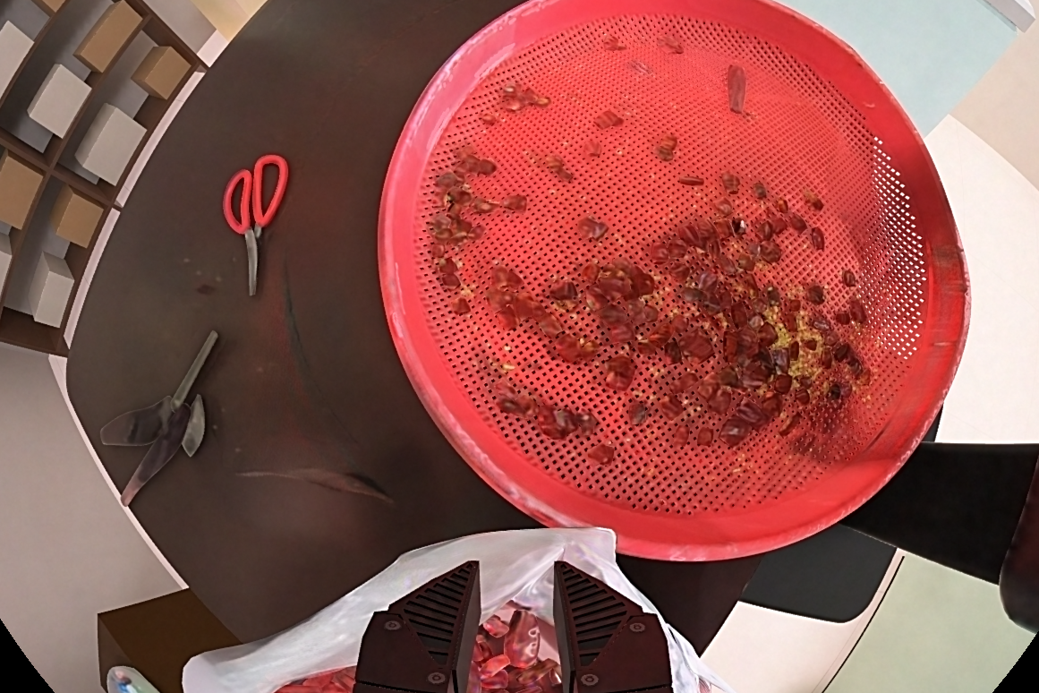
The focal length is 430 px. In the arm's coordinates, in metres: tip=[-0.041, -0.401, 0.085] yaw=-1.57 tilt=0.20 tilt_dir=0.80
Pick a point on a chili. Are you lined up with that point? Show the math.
Chili: pixel (517, 647)
Spot straight below the gripper: (524, 569)
Error right in the image ≈ -0.007 m
Error up in the image ≈ -0.061 m
Image right, in the arm's axes = (cos(yaw), sin(yaw)) = (cos(-1.57), sin(-1.57)) = (0.001, -1.000)
Image up, in the arm's axes = (-sin(yaw), cos(yaw)) = (1.000, 0.001)
Move = error right × image right + error up × image up = -0.007 × (0.001, -1.000) + (-0.061) × (1.000, 0.001) = (-0.061, 0.007) m
Goal = tip + move = (-0.041, -0.401) + (-0.061, 0.007) = (-0.102, -0.394) m
Distance to move = √((-0.061)² + 0.007²) = 0.061 m
Lined up (within 0.02 m)? 0.061 ≥ 0.02, so no
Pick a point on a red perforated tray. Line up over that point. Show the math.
Red perforated tray: pixel (926, 367)
Spot straight below the gripper: (524, 569)
Error right in the image ≈ 0.322 m
Error up in the image ≈ 0.079 m
Image right, in the arm's axes = (cos(yaw), sin(yaw)) = (cos(-1.57), sin(-1.57)) = (0.001, -1.000)
Image up, in the arm's axes = (-sin(yaw), cos(yaw)) = (1.000, 0.001)
Move = error right × image right + error up × image up = 0.322 × (0.001, -1.000) + 0.079 × (1.000, 0.001) = (0.079, -0.322) m
Goal = tip + move = (-0.041, -0.401) + (0.079, -0.322) = (0.038, -0.723) m
Distance to move = √(0.079² + (-0.322)²) = 0.332 m
Lined up before the move (within 0.02 m)? 0.332 ≥ 0.02, so no
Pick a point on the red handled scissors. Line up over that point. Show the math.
Red handled scissors: pixel (253, 266)
Spot straight below the gripper: (524, 569)
Error right in the image ≈ -0.307 m
Error up in the image ≈ 0.204 m
Image right, in the arm's axes = (cos(yaw), sin(yaw)) = (cos(-1.57), sin(-1.57)) = (0.001, -1.000)
Image up, in the arm's axes = (-sin(yaw), cos(yaw)) = (1.000, 0.001)
Move = error right × image right + error up × image up = -0.307 × (0.001, -1.000) + 0.204 × (1.000, 0.001) = (0.204, 0.307) m
Goal = tip + move = (-0.041, -0.401) + (0.204, 0.307) = (0.163, -0.094) m
Distance to move = √(0.204² + 0.307²) = 0.369 m
Lined up before the move (within 0.02 m)? 0.369 ≥ 0.02, so no
